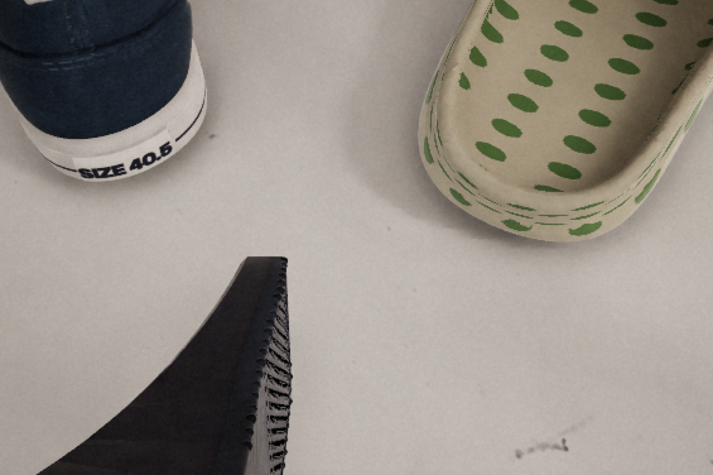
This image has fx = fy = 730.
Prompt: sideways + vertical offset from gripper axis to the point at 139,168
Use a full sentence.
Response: The sideways and vertical offset from the gripper's axis to the point at 139,168 is 10.3 cm left and 4.1 cm down.

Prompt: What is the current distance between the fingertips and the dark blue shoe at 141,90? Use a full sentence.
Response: Right now, the dark blue shoe at 141,90 is 16.0 cm from the gripper tips.

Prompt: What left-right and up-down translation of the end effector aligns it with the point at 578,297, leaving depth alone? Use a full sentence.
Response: To aim the arm at the point at 578,297, jog it 4.7 cm right and 7.2 cm down.

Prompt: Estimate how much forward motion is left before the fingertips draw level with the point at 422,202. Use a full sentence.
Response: In the pointing direction, the distance still to close between the jaws and the point at 422,202 is 13.1 cm.

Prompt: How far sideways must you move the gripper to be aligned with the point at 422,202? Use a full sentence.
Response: To line the gripper up with the point at 422,202, it needs to move 0.2 cm left.

